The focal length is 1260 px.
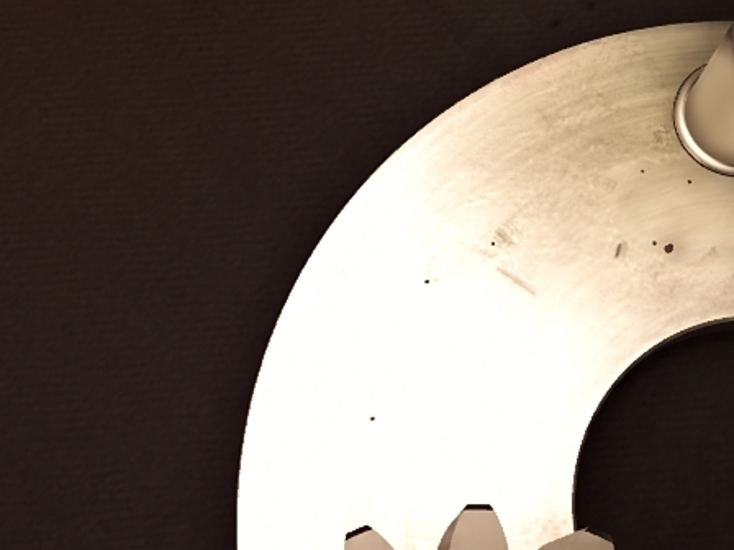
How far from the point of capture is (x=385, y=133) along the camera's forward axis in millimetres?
181

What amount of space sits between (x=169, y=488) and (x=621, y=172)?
0.245 ft

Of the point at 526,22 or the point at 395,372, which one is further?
the point at 526,22

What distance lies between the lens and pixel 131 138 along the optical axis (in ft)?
0.595

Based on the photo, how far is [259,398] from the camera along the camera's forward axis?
0.536ft

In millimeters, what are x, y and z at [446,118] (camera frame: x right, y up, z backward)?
(11, 22, -173)

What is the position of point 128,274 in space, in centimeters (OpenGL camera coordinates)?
(-3.3, 0.0, -17.6)

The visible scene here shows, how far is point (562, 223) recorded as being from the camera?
16.9cm

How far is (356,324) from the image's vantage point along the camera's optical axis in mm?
166

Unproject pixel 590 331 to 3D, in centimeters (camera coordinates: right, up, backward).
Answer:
(3.0, -0.7, -16.6)

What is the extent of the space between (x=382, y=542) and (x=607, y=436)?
89 millimetres

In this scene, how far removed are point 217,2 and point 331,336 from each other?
0.182 ft

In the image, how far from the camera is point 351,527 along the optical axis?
6.27 inches

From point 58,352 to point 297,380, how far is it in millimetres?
35

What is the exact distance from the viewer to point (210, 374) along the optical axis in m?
0.173

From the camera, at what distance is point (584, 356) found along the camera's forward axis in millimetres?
165

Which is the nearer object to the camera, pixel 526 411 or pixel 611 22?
pixel 526 411

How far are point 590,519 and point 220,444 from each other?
0.051 meters

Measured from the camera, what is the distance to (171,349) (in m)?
0.173
